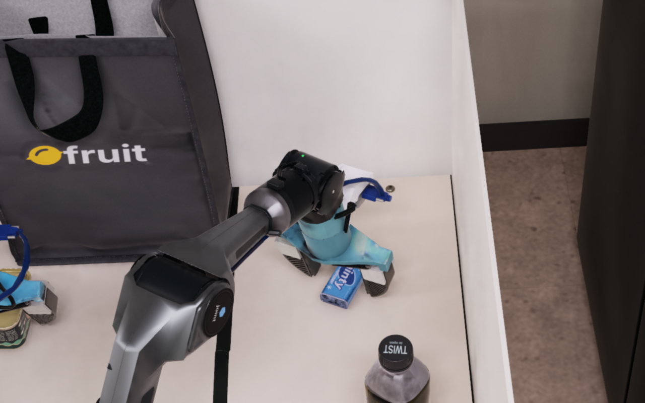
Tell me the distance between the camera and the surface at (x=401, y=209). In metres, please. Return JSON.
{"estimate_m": 1.81}
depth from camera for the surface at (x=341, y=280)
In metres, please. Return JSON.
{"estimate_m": 1.71}
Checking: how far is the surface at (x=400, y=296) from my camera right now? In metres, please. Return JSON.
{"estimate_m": 1.70}
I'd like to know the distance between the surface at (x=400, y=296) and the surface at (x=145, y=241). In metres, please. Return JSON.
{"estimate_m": 0.36}
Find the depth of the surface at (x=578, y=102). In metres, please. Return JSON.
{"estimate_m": 2.90}
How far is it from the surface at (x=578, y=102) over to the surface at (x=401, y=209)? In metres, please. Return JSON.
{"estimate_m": 1.21}
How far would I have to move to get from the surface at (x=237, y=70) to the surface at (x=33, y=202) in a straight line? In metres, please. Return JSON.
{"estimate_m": 0.32}
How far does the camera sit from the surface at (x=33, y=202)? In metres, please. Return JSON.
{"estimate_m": 1.70}
